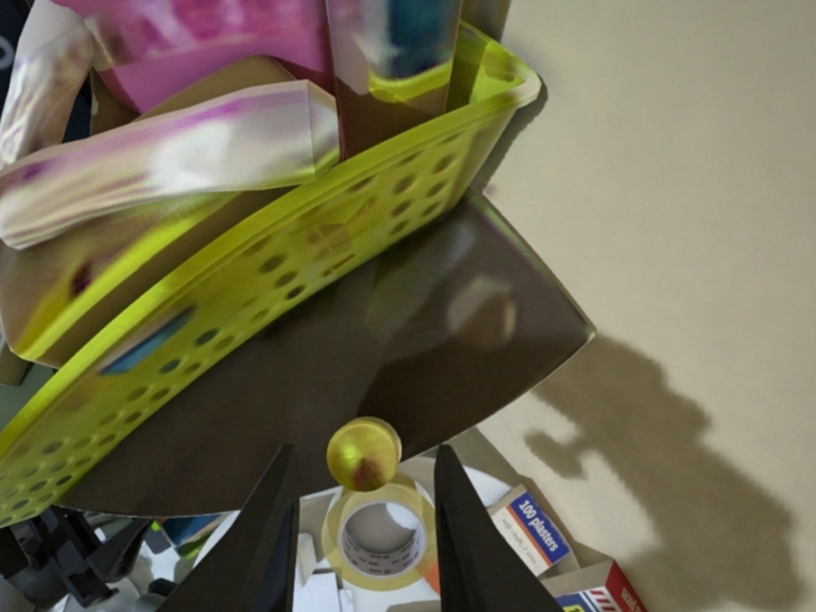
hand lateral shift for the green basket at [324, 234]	left 0.011 m
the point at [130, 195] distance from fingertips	0.090 m
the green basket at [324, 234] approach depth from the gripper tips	0.039 m
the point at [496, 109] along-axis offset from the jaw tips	0.044 m
